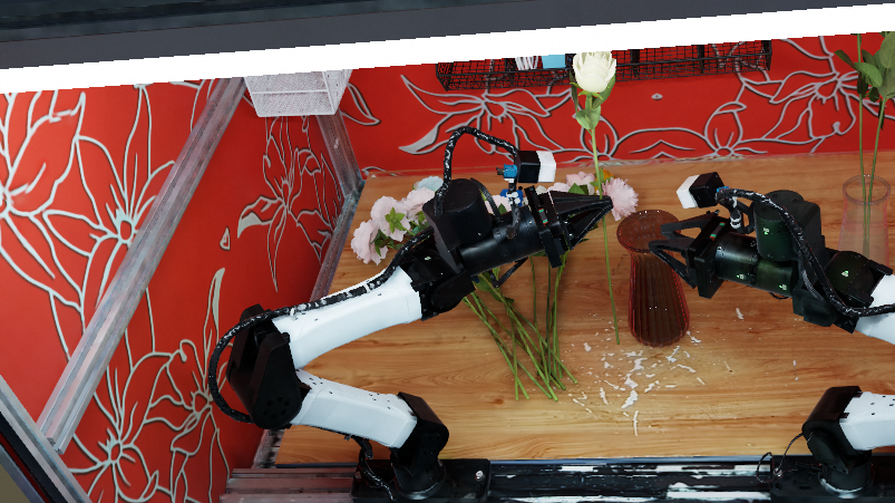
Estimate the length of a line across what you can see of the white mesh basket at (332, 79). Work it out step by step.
Physical size ≈ 14.7 cm
Edge pixels: (250, 97), (344, 91)
Size in the image = sqrt((344 - 250)^2 + (97 - 91)^2) = 94 px
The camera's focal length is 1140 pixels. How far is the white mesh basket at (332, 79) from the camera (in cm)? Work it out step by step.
Distance = focal length * physical size / size in the image = 1140 * 14.7 / 94 = 178.3 cm
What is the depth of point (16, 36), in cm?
86.4
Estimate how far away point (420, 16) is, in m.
0.819
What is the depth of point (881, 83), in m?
1.677
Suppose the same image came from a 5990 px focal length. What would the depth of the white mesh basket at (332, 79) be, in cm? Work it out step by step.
Distance = focal length * physical size / size in the image = 5990 * 14.7 / 94 = 936.7 cm
